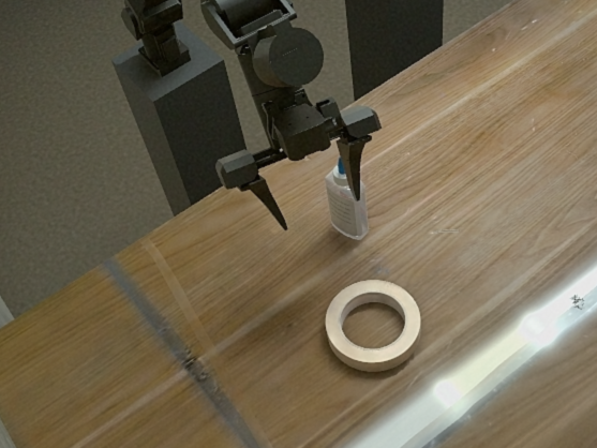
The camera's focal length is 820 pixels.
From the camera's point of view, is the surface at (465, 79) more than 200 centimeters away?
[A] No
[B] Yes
A

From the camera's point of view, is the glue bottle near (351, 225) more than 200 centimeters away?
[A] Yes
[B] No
B

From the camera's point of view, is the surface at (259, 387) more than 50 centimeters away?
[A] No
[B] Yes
B

